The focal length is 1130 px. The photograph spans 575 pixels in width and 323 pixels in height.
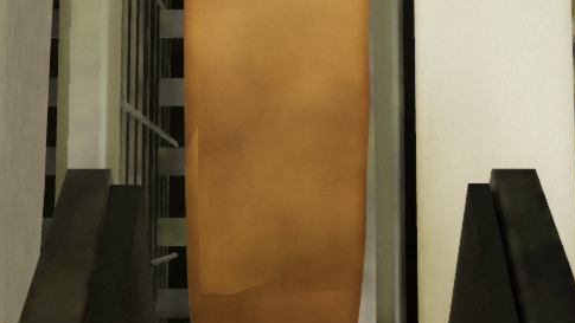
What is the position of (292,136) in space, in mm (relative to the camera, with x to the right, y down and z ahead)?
(0, -2, 96)

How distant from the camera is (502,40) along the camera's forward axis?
0.146 m

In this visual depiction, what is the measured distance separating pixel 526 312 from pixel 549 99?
0.190 ft

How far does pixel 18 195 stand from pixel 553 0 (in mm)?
86

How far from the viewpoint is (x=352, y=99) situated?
95 millimetres

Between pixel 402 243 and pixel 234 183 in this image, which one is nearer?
pixel 234 183

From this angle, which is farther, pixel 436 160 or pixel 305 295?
pixel 436 160

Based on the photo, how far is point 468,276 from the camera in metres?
0.105

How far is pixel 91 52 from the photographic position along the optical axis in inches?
5.80

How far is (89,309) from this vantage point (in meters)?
0.094

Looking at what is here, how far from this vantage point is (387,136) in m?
0.146

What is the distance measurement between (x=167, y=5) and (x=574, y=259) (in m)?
0.129

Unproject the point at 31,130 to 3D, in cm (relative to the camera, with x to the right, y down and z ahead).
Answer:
(-4.2, -0.5, 18.5)

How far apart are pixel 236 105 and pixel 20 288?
0.097 meters

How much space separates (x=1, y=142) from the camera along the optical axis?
0.159 m

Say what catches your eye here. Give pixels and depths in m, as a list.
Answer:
- bread slice (280,272): 0.100 m

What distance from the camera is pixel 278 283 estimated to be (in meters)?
0.101
